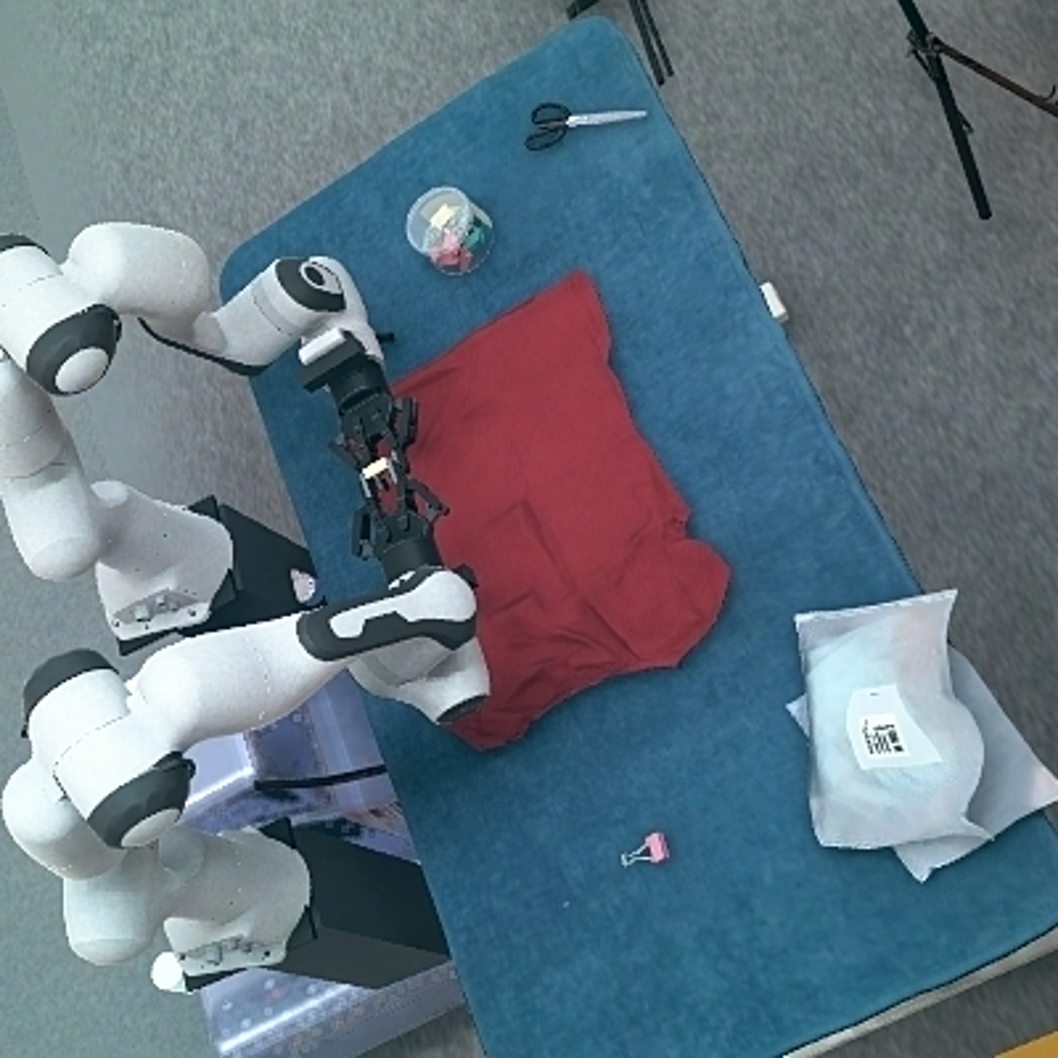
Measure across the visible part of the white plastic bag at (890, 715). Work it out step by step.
Actual span ≈ 27.6 cm
Endpoints: (878, 606), (904, 843)
Span in pixels = sqrt((904 - 878)^2 + (843 - 606)^2) = 238 px
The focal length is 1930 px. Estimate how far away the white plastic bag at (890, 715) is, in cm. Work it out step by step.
Distance from the camera = focal length * actual span / span in pixels = 1930 * 27.6 / 238 = 223.8 cm
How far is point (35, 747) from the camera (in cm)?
199.0
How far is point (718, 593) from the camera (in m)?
2.36
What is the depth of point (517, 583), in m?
2.50
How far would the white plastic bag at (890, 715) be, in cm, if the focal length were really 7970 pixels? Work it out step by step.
Distance from the camera = focal length * actual span / span in pixels = 7970 * 27.6 / 238 = 924.3 cm
